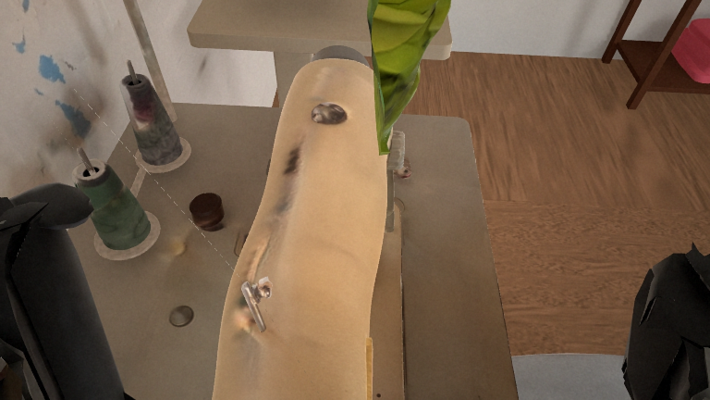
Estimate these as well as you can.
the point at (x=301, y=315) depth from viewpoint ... 29 cm.
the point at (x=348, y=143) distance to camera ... 38 cm.
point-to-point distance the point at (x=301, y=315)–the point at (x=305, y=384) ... 5 cm.
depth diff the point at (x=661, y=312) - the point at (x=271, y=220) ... -27 cm.
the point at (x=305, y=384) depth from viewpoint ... 26 cm.
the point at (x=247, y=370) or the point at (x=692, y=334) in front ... The point at (x=692, y=334).
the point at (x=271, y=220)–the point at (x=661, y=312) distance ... 29 cm.
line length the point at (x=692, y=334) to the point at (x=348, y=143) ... 32 cm.
